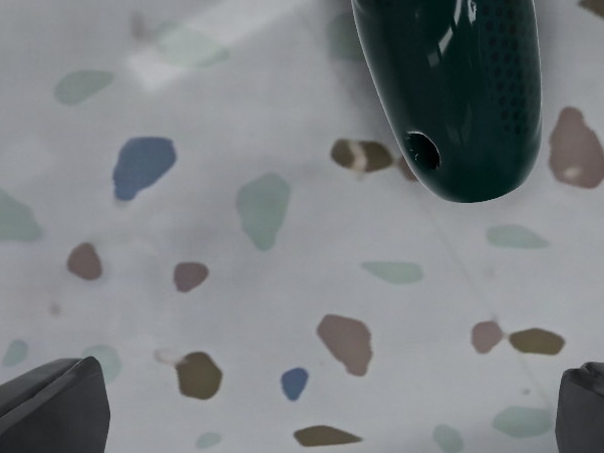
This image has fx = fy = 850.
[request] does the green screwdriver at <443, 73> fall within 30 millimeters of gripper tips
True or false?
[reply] false
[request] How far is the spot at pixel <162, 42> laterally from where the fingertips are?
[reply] left 36 millimeters
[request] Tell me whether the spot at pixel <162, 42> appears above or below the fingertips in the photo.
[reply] above
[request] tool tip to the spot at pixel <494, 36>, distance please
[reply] ~62 millimeters
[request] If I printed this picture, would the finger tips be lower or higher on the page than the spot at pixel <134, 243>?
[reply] lower
